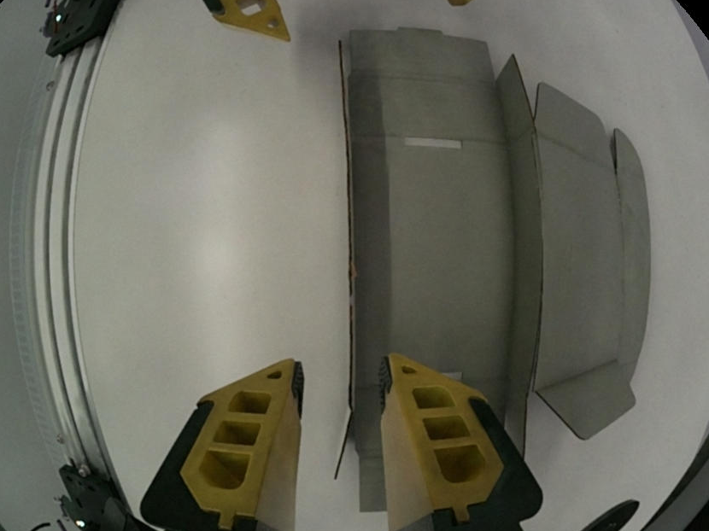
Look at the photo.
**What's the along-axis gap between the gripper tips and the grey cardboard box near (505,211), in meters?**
0.091 m

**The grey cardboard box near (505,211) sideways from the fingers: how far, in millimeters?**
right: 97 mm

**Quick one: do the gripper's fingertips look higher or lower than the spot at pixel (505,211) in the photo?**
lower

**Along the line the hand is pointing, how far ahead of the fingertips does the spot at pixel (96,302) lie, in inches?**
2.7 in

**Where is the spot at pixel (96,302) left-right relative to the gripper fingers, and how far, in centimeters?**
left: 18.3 cm

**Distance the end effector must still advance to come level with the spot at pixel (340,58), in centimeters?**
10.4 cm

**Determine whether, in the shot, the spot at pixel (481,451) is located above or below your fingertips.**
below

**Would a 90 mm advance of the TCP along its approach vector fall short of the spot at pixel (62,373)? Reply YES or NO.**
NO

